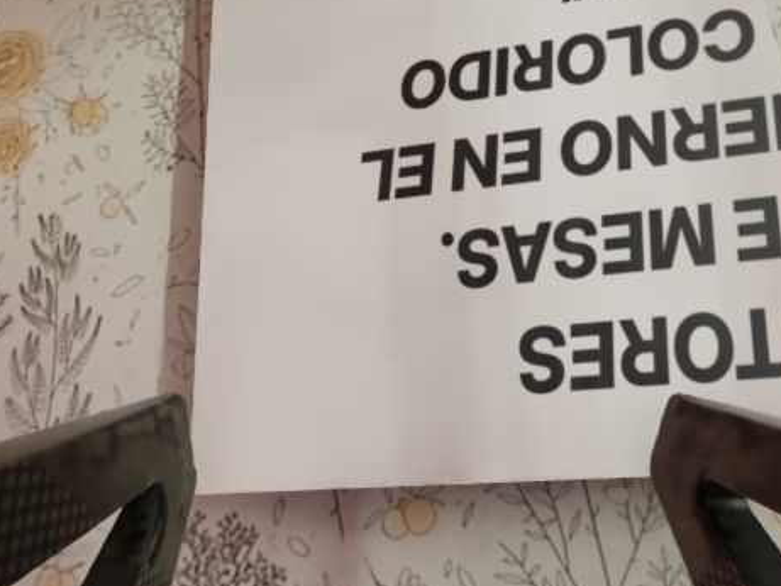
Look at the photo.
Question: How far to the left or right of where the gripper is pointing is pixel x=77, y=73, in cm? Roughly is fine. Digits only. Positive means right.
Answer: -13

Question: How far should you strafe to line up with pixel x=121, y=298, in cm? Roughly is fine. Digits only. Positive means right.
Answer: -10

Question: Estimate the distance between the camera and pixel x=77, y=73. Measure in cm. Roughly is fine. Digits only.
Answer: 22

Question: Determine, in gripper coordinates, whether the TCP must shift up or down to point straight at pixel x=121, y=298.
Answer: down

